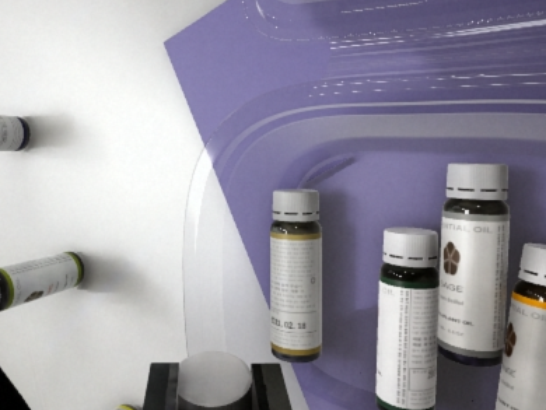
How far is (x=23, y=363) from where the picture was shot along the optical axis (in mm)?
333

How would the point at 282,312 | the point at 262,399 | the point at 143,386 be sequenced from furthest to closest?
the point at 143,386 → the point at 282,312 → the point at 262,399

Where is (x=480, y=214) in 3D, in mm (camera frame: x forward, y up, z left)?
(200, -3, -77)

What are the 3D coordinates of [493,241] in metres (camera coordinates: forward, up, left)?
(0.201, -0.013, -0.081)

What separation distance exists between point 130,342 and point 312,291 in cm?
13.2

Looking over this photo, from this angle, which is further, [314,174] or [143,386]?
[143,386]

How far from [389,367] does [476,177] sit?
85 mm

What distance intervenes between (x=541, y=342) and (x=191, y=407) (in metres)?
0.138

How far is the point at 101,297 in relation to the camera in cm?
30.3

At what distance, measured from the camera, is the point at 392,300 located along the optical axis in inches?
8.46

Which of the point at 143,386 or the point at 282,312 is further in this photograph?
the point at 143,386

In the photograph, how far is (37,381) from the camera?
1.080 feet

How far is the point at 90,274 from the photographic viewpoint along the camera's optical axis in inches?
12.01

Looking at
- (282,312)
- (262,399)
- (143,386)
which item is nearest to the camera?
(262,399)

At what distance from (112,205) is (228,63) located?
0.112 m

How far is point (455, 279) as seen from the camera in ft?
0.677

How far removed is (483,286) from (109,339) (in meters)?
0.214

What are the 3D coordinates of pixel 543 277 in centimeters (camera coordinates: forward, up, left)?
(19.7, -2.6, -9.7)

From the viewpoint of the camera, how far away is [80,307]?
31.0 centimetres

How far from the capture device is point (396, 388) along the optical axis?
21.7 cm

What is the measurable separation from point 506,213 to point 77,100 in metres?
0.240

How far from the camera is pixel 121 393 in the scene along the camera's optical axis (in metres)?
0.304
